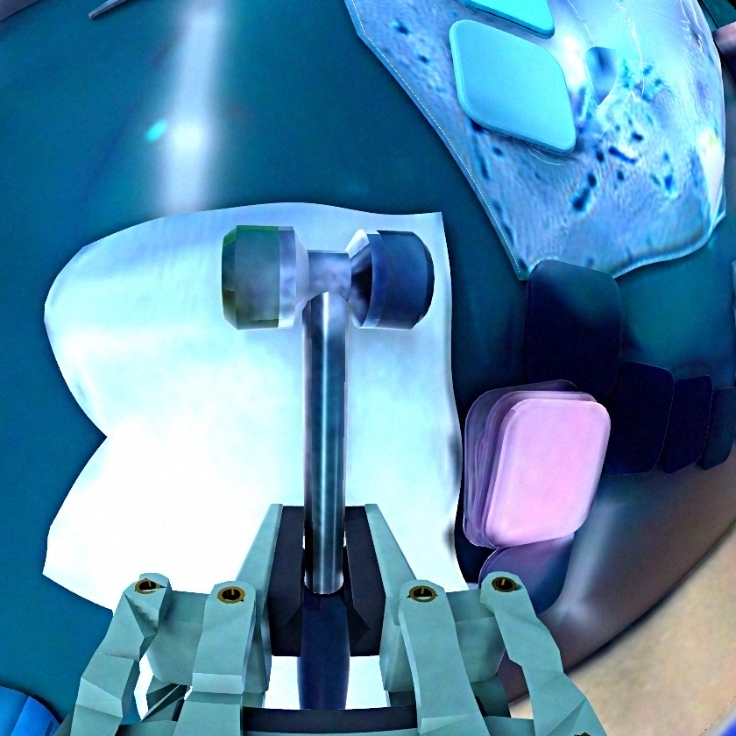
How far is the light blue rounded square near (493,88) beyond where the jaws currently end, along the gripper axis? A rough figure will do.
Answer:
1 inch
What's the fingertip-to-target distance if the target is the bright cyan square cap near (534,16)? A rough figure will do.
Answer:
11 inches
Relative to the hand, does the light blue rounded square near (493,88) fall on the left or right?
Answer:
right
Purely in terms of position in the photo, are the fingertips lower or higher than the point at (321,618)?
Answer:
higher
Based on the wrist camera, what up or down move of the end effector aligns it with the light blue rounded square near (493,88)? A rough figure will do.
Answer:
7 inches up
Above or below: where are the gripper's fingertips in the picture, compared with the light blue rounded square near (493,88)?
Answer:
below
